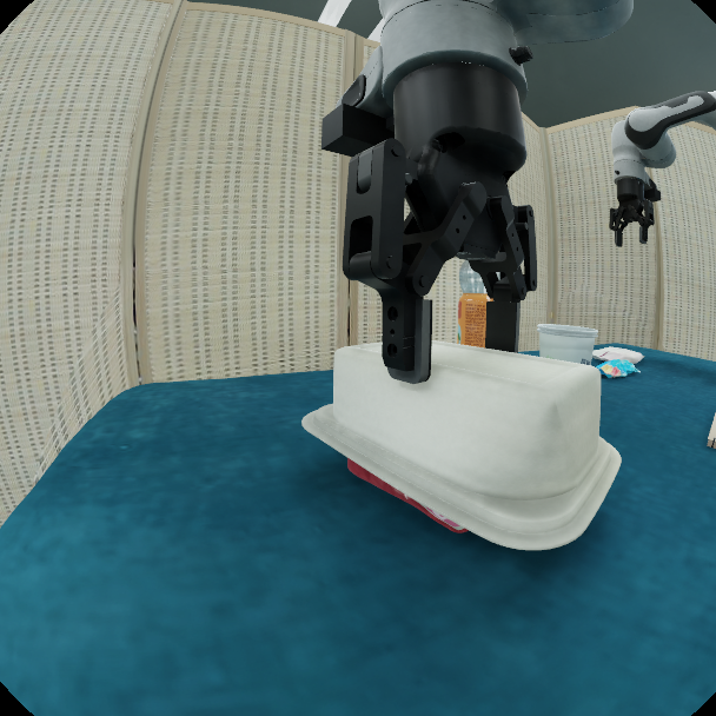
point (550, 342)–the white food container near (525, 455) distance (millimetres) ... 264
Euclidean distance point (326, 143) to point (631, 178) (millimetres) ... 802
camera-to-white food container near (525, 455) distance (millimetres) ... 108
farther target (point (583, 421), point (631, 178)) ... point (631, 178)
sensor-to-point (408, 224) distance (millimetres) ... 157
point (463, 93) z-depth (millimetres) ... 119
